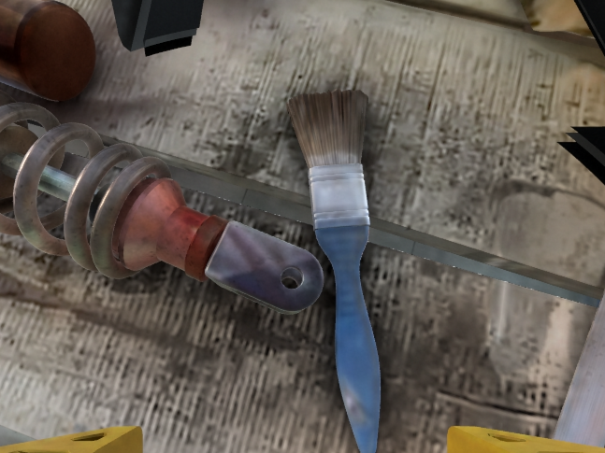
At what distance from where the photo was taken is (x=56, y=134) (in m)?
0.124

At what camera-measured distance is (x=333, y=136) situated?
17.5cm

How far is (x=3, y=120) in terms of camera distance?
0.124 metres

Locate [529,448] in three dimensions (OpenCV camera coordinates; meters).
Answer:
(0.042, 0.041, 0.069)

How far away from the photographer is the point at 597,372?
16.3 centimetres

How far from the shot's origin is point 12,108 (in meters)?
0.128

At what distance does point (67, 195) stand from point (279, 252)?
97 mm

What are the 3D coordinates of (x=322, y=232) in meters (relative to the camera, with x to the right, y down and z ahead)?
(0.008, 0.002, 0.167)

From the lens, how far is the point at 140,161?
5.06 inches

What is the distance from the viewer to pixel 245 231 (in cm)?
13.0

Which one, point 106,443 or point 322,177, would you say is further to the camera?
point 322,177

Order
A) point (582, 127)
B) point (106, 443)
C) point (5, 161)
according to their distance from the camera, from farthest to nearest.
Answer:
1. point (5, 161)
2. point (106, 443)
3. point (582, 127)

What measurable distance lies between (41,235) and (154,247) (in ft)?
0.150

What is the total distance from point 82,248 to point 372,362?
5.21 inches

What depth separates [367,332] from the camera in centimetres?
16.1

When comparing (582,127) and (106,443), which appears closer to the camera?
(582,127)

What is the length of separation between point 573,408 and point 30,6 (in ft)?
1.001
